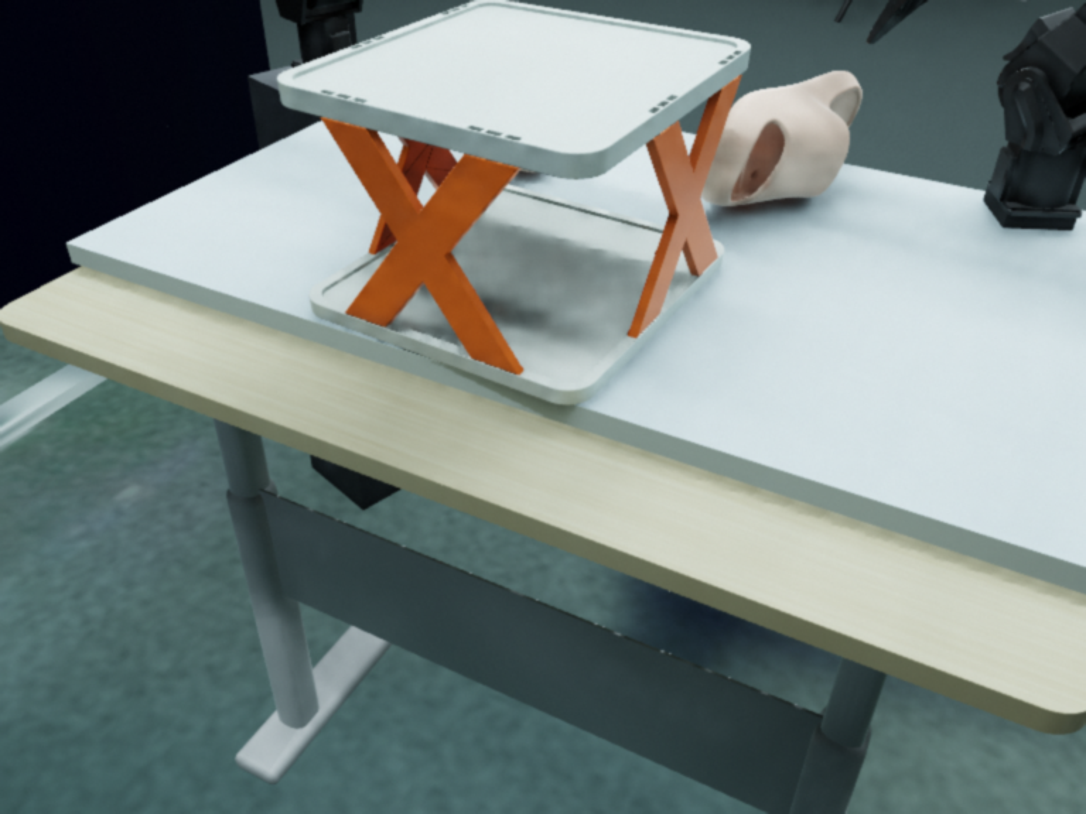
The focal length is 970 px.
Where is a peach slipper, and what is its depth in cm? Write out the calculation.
Position in the image: (772, 146)
Endpoints: (775, 87), (788, 197)
Apparent size = sqrt((788 - 775)^2 + (197 - 87)^2) = 111 px
True size ≈ 9.8 cm
Distance = focal length * true size / apparent size = 970 * 9.8 / 111 = 85.6 cm
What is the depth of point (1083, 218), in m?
0.888
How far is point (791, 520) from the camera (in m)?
0.585
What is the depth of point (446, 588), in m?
0.879
